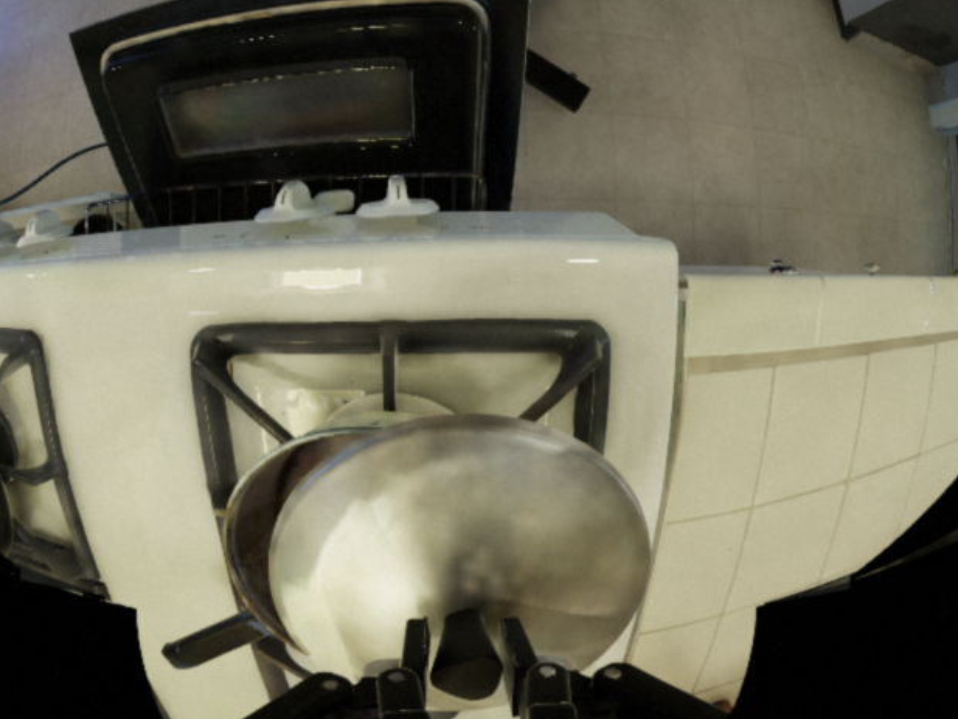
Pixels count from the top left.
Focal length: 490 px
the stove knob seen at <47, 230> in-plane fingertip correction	13.9 in left / 8.5 in up.
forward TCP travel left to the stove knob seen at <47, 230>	6.2 in.
